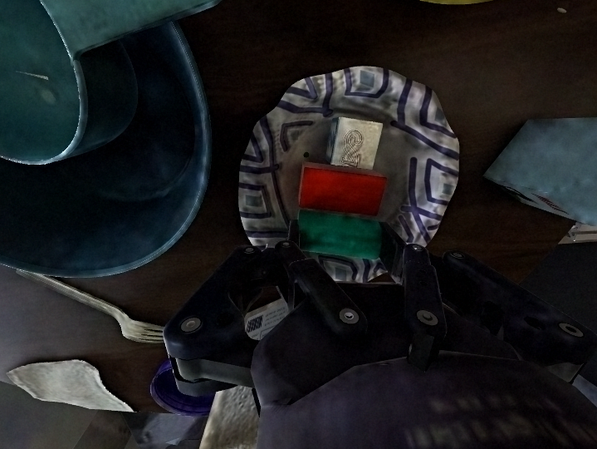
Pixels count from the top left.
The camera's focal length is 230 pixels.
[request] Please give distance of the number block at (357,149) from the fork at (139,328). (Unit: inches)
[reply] 10.2
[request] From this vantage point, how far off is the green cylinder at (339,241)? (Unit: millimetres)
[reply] 154
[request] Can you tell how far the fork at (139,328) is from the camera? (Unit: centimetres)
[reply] 23.2
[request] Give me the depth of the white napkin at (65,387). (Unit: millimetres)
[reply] 271
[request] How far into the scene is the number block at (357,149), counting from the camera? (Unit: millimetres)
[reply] 151
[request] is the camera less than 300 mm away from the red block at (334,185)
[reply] yes
